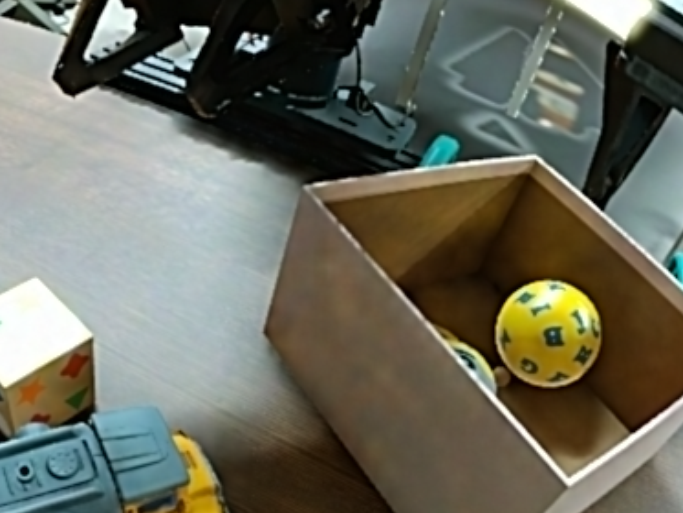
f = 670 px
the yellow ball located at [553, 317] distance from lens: 368 mm
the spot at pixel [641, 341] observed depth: 380 mm
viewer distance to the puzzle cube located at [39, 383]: 269 mm
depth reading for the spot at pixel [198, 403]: 332 mm
